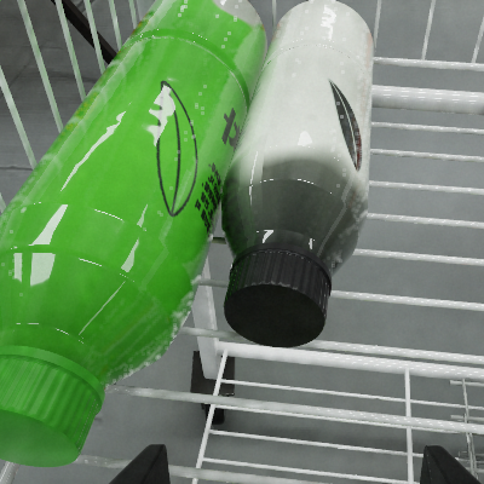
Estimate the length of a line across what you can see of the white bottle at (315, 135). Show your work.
Physical size ≈ 4.9 cm
Opposite edges: (243, 122), (370, 145)
Apparent size = √((370 − 243)² + (145 − 122)²) = 129 px
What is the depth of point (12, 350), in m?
0.131
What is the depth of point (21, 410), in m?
0.123
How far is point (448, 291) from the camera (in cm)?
69.0
